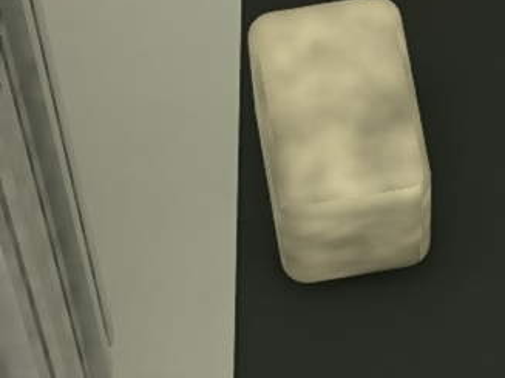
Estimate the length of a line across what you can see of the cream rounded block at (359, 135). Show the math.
True size ≈ 7.1 cm
Opposite edges: (262, 152), (421, 125)
Size in pixels = sqrt((421 - 262)^2 + (152 - 125)^2) = 161 px
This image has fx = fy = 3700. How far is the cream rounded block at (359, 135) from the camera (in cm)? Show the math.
Depth = focal length * true size / size in pixels = 3700 * 7.1 / 161 = 163.2 cm
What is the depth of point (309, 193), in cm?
163.0
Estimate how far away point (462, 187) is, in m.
1.75
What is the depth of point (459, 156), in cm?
175.5
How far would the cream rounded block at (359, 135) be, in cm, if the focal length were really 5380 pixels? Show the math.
Depth = focal length * true size / size in pixels = 5380 * 7.1 / 161 = 237.3 cm
